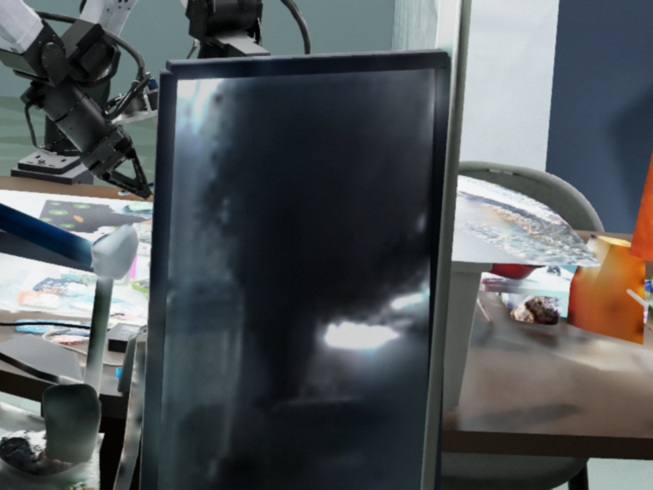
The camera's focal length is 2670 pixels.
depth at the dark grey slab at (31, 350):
3.06m
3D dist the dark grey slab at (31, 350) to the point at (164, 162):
0.57m
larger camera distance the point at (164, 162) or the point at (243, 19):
the point at (243, 19)
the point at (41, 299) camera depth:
3.25m
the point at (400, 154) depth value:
2.66m
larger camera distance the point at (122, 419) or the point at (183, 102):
the point at (122, 419)
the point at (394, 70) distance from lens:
2.63m
